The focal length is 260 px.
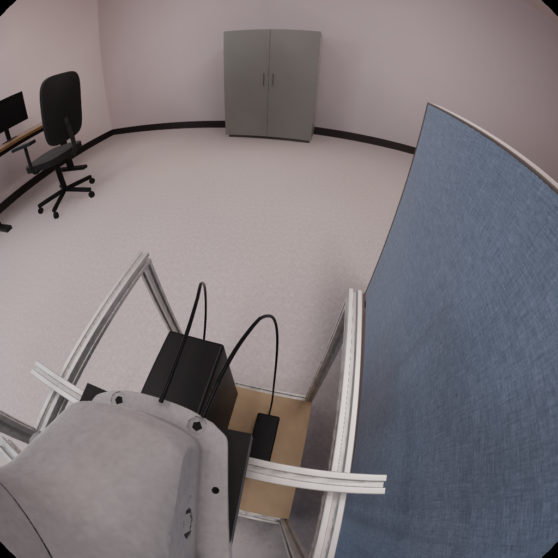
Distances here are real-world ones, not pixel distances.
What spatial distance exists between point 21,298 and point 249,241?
145.6 centimetres

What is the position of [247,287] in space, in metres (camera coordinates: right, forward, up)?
(-0.144, 1.186, -0.038)

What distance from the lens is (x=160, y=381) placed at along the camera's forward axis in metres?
0.418

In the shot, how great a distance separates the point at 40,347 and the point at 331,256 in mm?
1546

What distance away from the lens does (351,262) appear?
133.2cm

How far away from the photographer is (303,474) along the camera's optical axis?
0.186 meters

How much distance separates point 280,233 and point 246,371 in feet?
2.721

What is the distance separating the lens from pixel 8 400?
641mm

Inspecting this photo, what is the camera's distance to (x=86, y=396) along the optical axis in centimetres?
19.1

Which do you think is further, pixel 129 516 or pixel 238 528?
pixel 238 528

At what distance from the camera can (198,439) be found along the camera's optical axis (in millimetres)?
179

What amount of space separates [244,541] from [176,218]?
1655mm

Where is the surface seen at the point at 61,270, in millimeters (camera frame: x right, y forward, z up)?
(-1294, 1202, 50)

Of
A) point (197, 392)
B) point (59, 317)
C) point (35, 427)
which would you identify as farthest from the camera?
point (59, 317)

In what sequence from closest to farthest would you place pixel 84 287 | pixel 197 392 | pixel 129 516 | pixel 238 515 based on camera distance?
pixel 129 516 < pixel 197 392 < pixel 238 515 < pixel 84 287

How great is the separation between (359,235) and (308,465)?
124.5 cm

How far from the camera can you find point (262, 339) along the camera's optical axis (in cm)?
100.5

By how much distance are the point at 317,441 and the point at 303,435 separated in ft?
0.556

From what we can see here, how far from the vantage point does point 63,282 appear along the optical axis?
114.0 cm

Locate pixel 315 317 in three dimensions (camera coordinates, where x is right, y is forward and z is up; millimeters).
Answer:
(151, 1088, -160)

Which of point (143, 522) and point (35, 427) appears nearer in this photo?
point (143, 522)

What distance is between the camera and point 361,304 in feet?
1.125

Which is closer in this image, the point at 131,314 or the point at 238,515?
the point at 238,515
